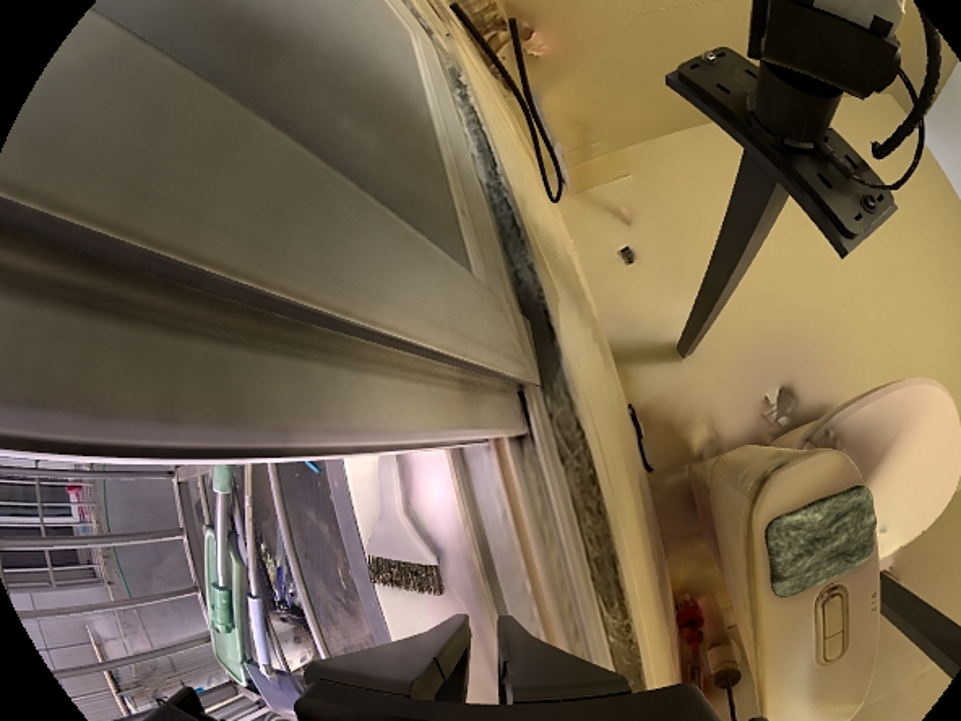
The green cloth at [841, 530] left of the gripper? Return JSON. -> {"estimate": false}
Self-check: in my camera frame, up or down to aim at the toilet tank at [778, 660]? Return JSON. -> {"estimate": "down"}
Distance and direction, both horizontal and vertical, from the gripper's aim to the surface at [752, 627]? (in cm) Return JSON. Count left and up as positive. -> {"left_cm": -27.1, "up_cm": -16.6}
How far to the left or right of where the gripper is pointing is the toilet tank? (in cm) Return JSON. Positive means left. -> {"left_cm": -30.0}
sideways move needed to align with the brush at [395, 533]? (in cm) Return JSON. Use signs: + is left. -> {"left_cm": 8.1}
